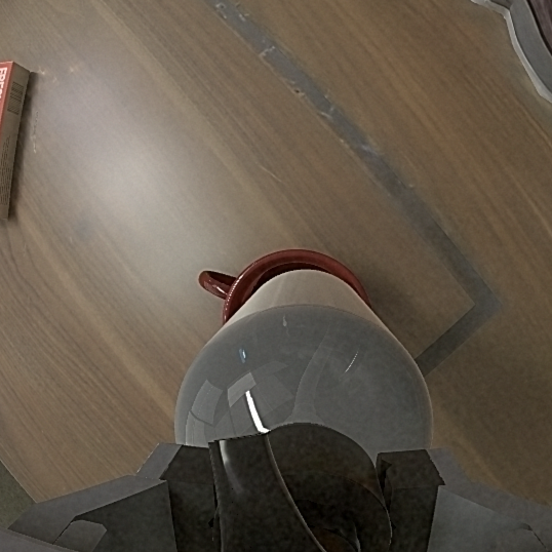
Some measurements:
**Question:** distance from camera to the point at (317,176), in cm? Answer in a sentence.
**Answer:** The point at (317,176) has a depth from the camera of 32.6 cm.

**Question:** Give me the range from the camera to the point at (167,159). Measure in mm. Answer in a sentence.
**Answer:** Along the camera's viewing axis, the point at (167,159) is 334 mm out.

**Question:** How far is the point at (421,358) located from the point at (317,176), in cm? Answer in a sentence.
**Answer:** Taking depth into account, the point at (421,358) and the point at (317,176) are 16.7 cm apart.

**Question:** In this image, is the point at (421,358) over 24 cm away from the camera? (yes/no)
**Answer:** yes

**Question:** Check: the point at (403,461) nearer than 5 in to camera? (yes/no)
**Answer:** yes

